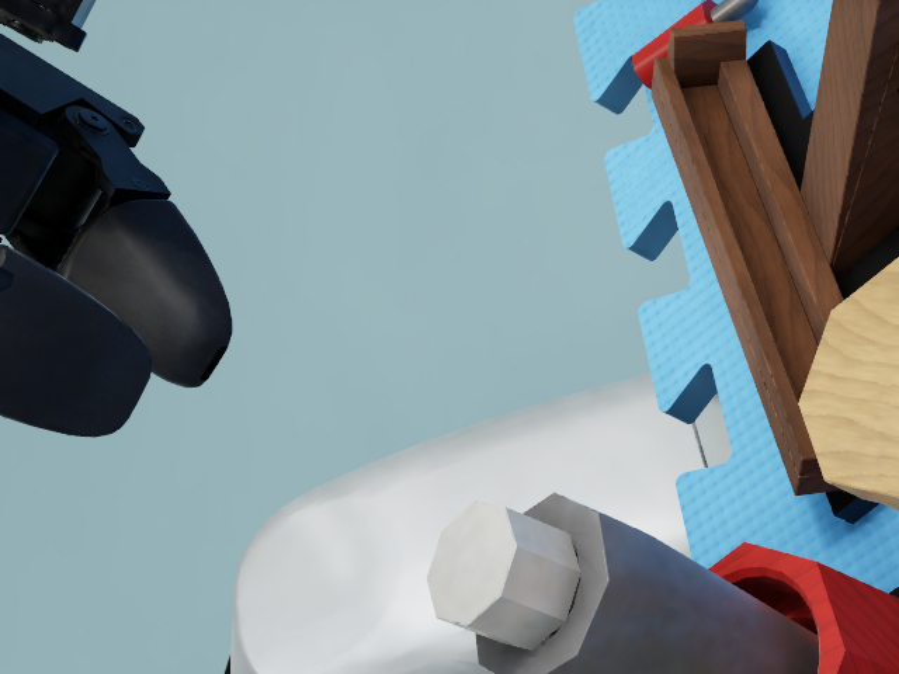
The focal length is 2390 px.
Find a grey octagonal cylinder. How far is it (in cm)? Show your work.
Position in the image: (481, 553)
Edge pixels: (482, 635), (527, 516)
Size in pixels = √((527 − 482)² + (635 − 516)²) = 127 px
True size ≈ 2.3 cm
Depth = focal length × true size / size in pixels = 2390 × 2.3 / 127 = 43.3 cm
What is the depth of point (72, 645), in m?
1.51
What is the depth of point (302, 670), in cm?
72.1
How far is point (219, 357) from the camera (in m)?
0.42
